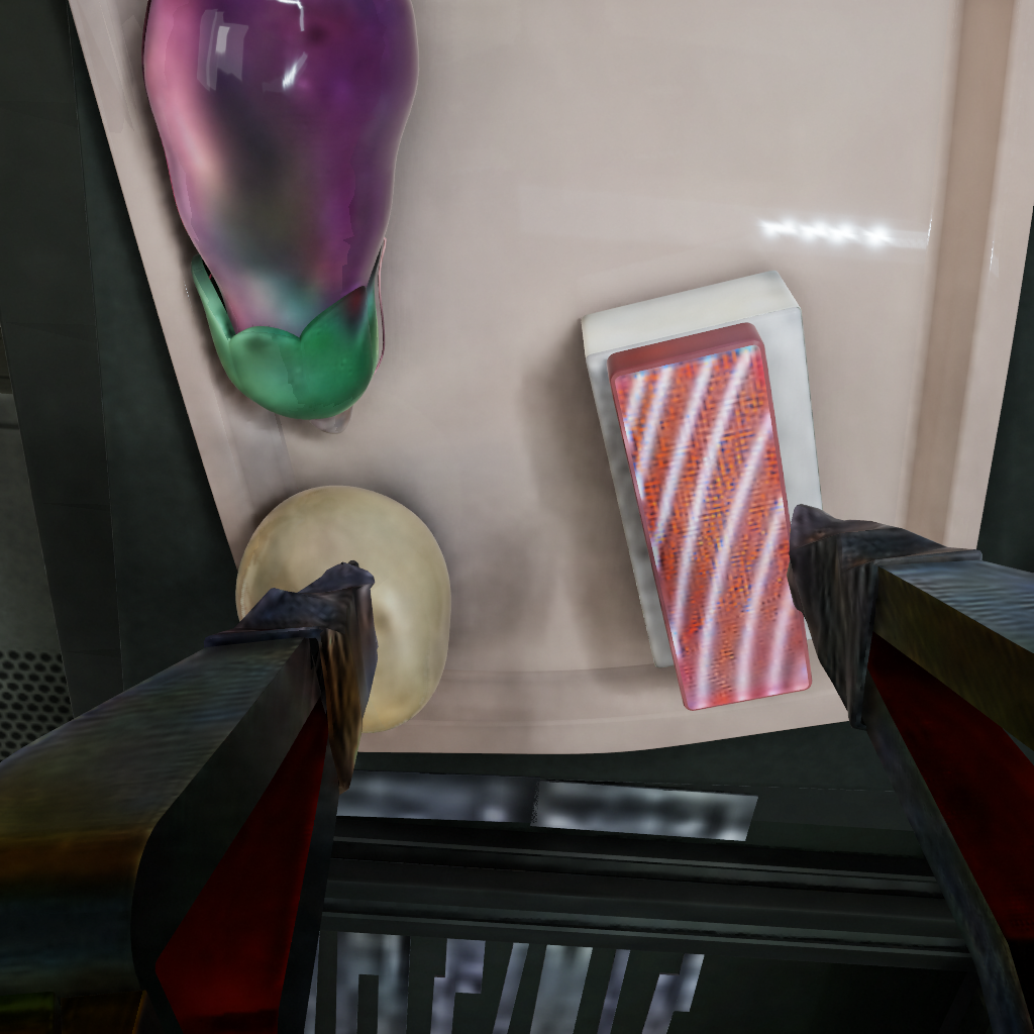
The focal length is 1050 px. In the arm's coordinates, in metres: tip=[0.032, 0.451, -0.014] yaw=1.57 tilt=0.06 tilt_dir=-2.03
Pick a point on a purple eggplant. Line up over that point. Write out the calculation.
Purple eggplant: at (247, 160)
Spot straight below the gripper: (563, 381)
Gap right in the picture ≈ -0.042 m
Gap up in the picture ≈ 0.053 m
Picture right, in the arm's axes = (cos(yaw), sin(yaw)) = (cos(1.57), sin(1.57)) = (0.001, 1.000)
Picture up, in the arm's axes = (-sin(yaw), cos(yaw)) = (-1.000, 0.001)
Move = gap right · picture right + gap up · picture up = -0.042 · (0.001, 1.000) + 0.053 · (-1.000, 0.001) = (-0.053, -0.042) m
New position = tip + move = (0.032, 0.451) + (-0.053, -0.042) = (-0.021, 0.409) m
Distance to move = √((-0.053)² + (-0.042)²) = 0.068 m
Lined up to begin with (within 0.02 m)? 0.068 ≥ 0.02, so no
